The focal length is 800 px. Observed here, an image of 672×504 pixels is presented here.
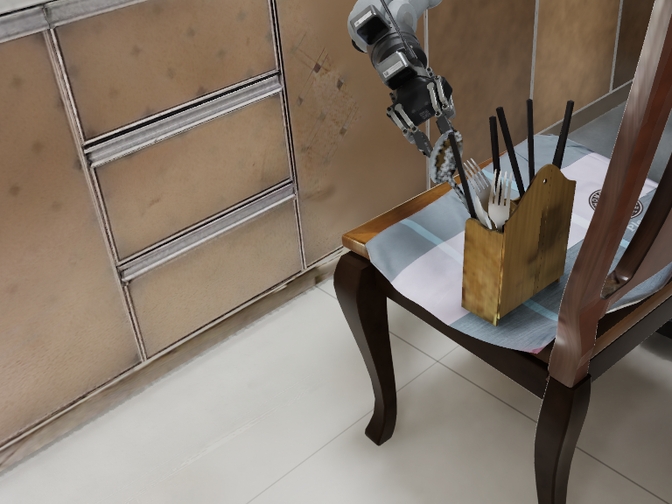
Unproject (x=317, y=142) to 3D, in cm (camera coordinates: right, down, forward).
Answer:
(-3.9, -22.8, 165.8)

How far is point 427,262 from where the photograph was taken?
1.14m

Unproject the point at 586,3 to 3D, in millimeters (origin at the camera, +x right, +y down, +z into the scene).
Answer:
(683, -676, 2143)

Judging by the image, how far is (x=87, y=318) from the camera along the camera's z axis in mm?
1442

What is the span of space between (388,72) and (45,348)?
2.603 feet

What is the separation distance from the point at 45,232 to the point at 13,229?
0.176 feet

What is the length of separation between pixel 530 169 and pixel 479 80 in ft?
3.15

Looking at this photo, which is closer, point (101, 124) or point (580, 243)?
point (580, 243)

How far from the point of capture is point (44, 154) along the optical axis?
1269mm

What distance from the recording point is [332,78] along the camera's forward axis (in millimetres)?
1619

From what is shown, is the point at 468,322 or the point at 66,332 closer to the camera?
the point at 468,322

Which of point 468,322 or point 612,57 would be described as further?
point 612,57

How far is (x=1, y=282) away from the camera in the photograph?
51.33 inches

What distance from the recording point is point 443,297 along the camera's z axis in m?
1.08

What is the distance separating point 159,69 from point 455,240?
0.58 m

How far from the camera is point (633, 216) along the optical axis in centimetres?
121.6

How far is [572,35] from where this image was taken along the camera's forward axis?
2.15 metres
